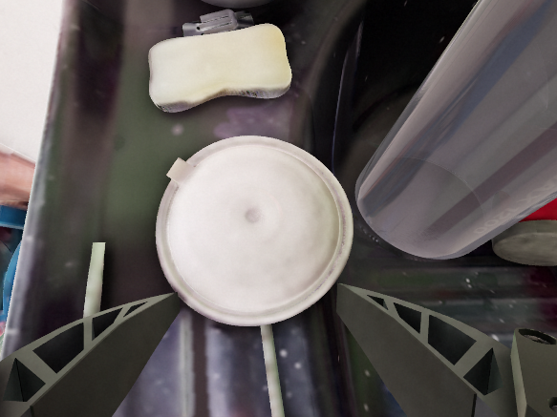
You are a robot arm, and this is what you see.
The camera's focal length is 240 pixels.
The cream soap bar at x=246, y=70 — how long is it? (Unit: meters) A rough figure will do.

Approximately 0.08 m.

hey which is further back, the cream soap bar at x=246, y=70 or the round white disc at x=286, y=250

The cream soap bar.

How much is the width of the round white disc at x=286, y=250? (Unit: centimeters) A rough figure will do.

Approximately 10 cm.

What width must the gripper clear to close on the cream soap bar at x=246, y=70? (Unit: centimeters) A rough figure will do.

Approximately 4 cm.

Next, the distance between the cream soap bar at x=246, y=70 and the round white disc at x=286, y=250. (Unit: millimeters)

Approximately 110 mm.

